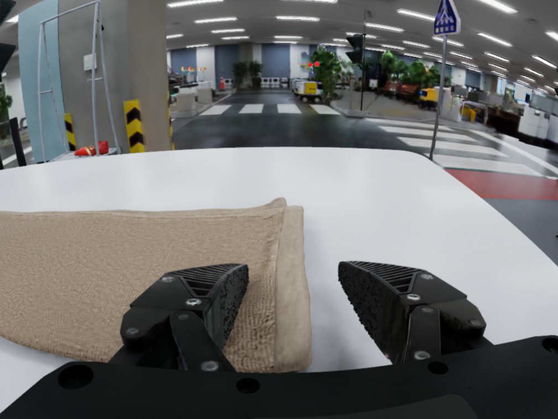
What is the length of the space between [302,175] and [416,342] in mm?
299

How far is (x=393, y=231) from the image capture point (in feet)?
0.766

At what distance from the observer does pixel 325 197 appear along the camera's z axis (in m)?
0.292

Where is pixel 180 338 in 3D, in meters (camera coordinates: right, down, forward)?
(-0.024, 0.031, 0.060)

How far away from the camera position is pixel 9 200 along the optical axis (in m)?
0.291

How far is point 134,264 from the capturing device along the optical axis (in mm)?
177

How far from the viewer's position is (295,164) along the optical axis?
0.383 metres

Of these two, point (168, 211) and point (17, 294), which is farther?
point (168, 211)

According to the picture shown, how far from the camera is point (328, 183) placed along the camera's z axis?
32.4 centimetres

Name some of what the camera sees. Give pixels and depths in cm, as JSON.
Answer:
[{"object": "rack", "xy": [98, 155], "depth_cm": 157.7}]

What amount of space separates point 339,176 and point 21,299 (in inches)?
13.75

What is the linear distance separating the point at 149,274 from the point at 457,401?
18.2 cm

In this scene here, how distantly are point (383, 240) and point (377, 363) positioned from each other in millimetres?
118

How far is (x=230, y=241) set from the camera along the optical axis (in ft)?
0.663

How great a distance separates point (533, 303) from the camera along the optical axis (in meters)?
0.140

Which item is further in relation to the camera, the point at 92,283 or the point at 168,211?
the point at 168,211

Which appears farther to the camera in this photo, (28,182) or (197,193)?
(28,182)

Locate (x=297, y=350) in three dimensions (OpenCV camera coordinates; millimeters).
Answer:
(8, 61, 111)
